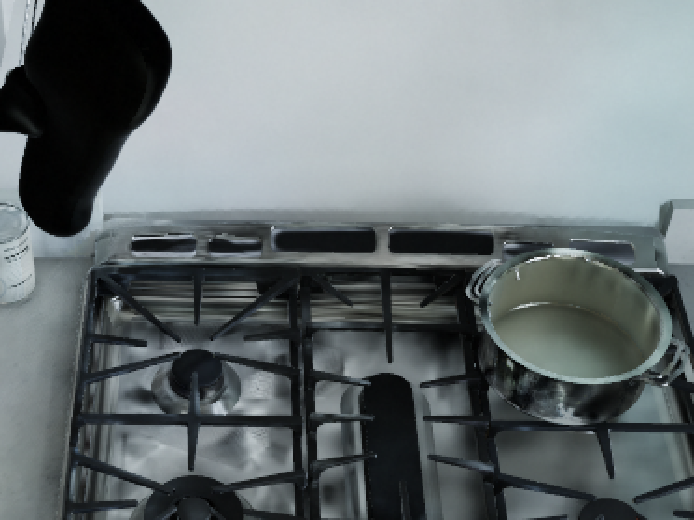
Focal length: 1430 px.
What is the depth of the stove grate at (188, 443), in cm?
170.1
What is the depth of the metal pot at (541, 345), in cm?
164.9
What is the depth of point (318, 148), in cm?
184.4
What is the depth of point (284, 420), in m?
1.700
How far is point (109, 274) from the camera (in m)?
1.877
